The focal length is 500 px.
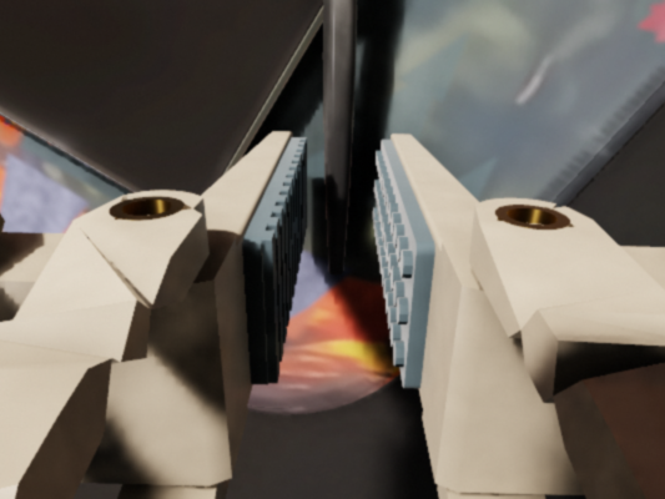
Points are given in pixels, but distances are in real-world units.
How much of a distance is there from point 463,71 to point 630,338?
3.59 inches

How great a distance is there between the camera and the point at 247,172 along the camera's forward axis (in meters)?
0.07

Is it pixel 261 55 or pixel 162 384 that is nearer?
pixel 162 384

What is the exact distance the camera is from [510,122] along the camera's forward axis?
11.0 cm

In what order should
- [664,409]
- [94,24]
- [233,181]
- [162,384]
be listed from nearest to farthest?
[664,409], [162,384], [233,181], [94,24]

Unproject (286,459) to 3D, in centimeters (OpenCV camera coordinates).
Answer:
(-1.4, 6.6, 15.6)

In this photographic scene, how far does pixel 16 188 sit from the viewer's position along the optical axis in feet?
0.39

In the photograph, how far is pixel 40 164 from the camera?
0.383 ft

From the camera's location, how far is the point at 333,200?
0.11 meters

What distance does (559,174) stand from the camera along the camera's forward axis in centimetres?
11.4

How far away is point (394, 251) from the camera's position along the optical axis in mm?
71

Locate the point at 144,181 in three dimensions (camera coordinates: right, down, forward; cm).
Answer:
(-4.1, -1.5, 10.9)

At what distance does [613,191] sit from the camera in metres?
0.12

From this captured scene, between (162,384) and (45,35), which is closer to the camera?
(162,384)

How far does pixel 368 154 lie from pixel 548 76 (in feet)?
0.14

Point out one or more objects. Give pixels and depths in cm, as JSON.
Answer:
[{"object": "dark grey rod", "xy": [333, 125], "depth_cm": 10.0}]

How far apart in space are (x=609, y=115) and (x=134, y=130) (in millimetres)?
102
